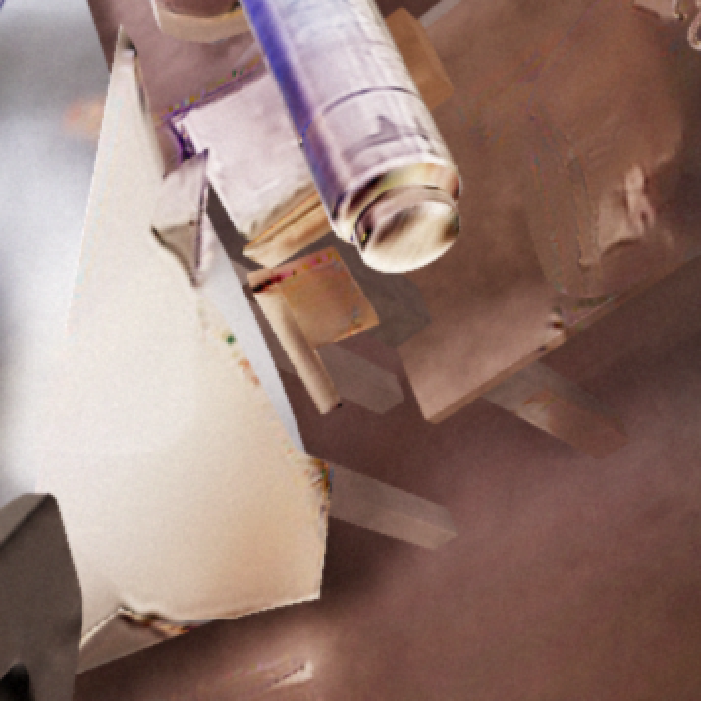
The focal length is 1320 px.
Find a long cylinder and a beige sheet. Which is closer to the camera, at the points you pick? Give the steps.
Long cylinder: pixel (358, 95), depth: about 38.6 cm
Beige sheet: pixel (258, 491), depth: about 117.0 cm
Comparison: 38.6 < 117.0
Closer: long cylinder
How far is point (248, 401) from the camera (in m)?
1.046
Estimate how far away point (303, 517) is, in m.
1.238
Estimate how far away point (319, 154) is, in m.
0.387
